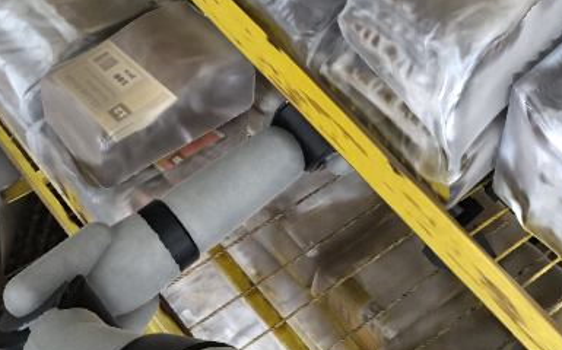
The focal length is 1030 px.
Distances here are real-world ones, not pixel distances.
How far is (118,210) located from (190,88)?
5.51 inches

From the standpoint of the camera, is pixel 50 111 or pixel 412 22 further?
pixel 50 111

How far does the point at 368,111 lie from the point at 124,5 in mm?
354

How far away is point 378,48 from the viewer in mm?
691

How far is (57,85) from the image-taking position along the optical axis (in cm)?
92.6

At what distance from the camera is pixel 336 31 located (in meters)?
0.766

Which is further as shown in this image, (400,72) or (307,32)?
(307,32)

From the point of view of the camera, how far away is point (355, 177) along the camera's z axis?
1162mm

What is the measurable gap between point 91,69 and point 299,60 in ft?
0.820

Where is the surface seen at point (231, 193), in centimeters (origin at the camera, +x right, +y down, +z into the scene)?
(-4.1, 1.5, 85.8)

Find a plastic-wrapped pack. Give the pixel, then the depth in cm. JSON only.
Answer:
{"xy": [168, 95], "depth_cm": 92.4}

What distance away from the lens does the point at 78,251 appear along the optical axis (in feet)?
2.679

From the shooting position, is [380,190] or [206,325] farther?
[206,325]

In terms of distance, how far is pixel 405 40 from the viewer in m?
0.676

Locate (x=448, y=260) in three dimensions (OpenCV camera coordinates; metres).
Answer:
(0.117, 0.060, 0.719)

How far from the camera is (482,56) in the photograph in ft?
2.108

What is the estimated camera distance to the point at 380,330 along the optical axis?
1057 millimetres

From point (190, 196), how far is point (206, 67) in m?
0.147
